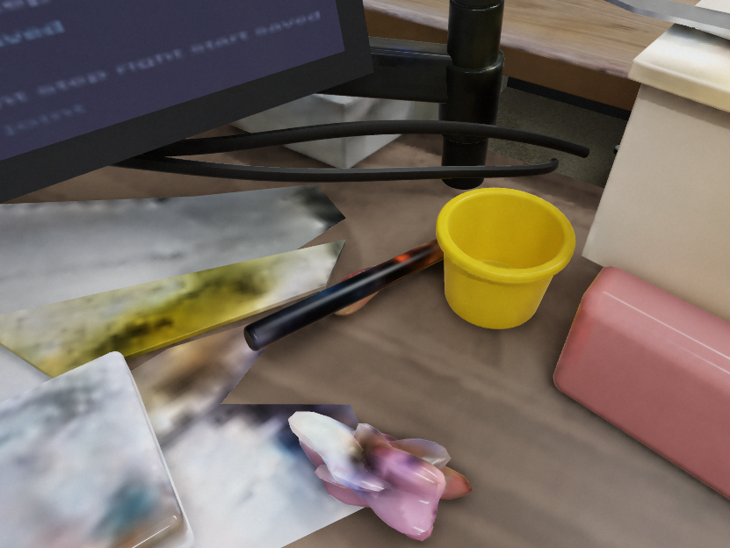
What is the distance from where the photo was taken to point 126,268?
0.40 meters

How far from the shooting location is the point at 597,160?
1.87 m

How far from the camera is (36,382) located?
0.33 m

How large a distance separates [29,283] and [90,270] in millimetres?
36

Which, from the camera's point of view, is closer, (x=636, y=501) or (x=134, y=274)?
(x=636, y=501)

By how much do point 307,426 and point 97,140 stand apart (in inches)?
6.20

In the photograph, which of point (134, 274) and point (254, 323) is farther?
point (134, 274)

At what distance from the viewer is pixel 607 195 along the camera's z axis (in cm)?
26.8

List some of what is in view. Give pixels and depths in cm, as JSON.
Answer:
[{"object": "pink container", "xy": [686, 378], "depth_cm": 25.6}, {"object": "yellow cup", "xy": [510, 232], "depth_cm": 37.9}, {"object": "black pen", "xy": [265, 331], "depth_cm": 31.4}, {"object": "yellow sheet", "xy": [196, 298], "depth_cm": 37.2}]

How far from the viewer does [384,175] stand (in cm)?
34.5

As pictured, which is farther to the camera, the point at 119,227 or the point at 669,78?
the point at 119,227

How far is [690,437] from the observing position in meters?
0.27

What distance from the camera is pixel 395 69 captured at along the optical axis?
38.8cm

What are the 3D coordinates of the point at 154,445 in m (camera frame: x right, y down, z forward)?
(-0.096, 0.078, 0.274)

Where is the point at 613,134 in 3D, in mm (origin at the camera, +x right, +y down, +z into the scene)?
(863, -484, 1986)

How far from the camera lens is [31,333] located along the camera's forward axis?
352mm

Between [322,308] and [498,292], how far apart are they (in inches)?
3.94

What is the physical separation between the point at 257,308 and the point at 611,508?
224 millimetres
